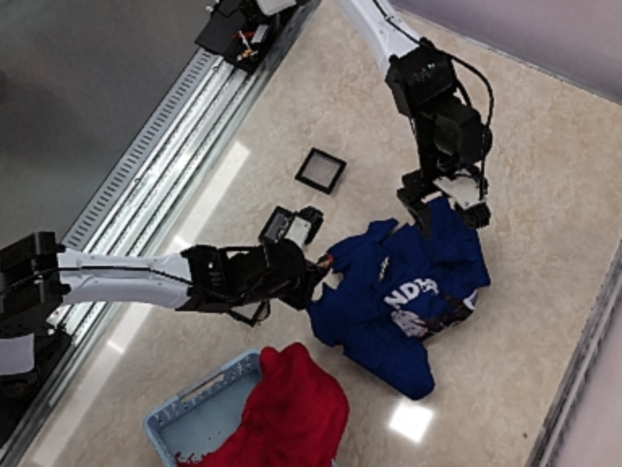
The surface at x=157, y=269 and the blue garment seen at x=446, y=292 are 1.7 ft apart.
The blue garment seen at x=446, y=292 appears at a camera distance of 4.5 ft.
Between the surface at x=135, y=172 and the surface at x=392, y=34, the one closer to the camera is the surface at x=392, y=34.
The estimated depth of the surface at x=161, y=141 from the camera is 5.0 ft.
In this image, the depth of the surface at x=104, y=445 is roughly 4.3 ft.
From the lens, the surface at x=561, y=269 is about 4.8 ft away.
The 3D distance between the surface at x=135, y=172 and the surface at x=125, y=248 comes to 0.5 ft.
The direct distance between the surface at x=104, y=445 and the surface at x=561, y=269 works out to 2.7 ft.
